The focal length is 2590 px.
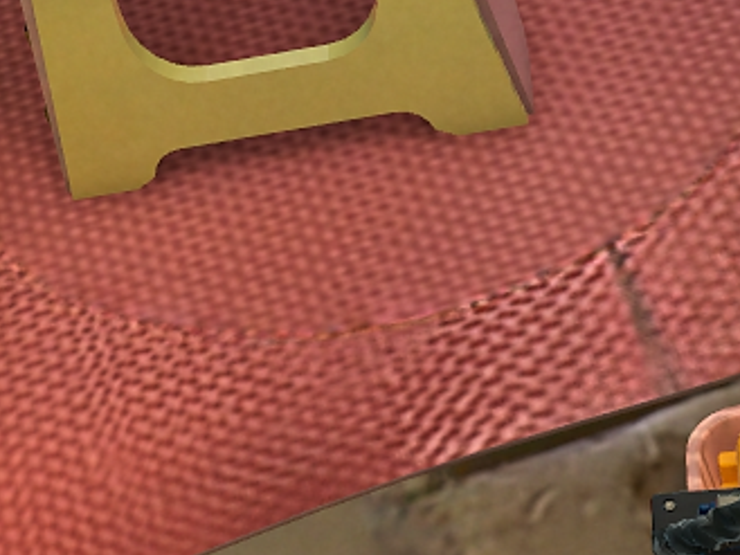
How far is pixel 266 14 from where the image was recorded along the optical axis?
3.801ft

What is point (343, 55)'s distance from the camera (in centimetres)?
105.8

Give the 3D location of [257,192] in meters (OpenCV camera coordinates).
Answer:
(-0.048, -0.036, 1.095)

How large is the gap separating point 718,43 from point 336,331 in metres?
0.20

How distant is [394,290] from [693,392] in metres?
0.15

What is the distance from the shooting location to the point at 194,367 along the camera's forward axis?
41.17 inches

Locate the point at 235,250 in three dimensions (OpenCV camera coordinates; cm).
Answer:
(-5.6, -1.1, 107.9)

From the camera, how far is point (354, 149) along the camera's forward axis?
1.10 metres

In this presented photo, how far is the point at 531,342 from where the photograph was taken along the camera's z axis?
101.6cm

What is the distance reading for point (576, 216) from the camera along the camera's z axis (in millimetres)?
1050

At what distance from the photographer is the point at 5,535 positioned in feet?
3.33

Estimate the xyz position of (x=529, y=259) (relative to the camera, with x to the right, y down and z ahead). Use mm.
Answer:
(64, -7, 1042)

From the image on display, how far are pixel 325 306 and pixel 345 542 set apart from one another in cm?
13.3

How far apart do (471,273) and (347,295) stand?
51 millimetres

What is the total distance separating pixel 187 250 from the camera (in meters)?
1.08

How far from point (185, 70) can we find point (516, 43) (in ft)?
0.46

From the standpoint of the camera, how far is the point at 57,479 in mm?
1026

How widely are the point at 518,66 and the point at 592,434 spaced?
0.630 feet
